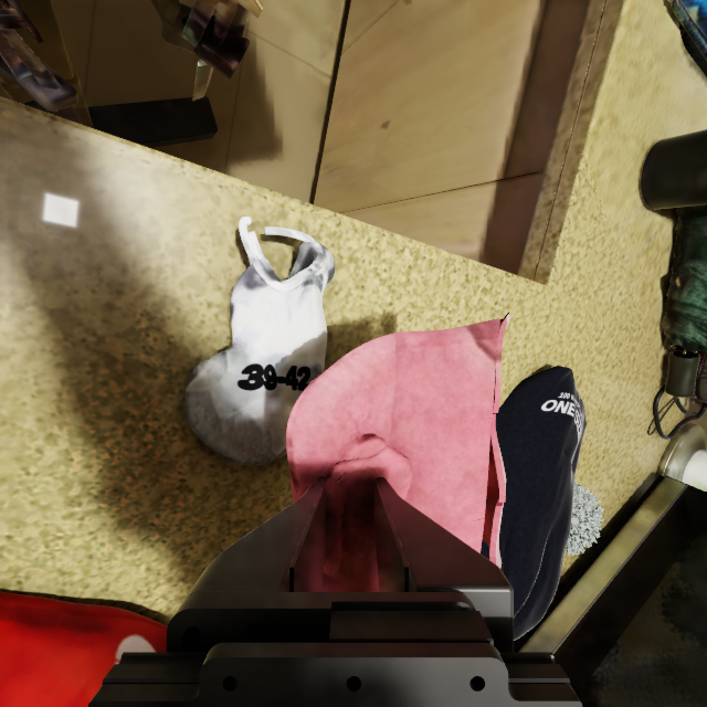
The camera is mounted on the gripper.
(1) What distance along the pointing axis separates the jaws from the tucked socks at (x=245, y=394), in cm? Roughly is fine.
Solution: I'd say 6 cm.
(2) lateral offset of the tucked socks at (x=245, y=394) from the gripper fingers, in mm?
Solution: Approximately 62 mm left.
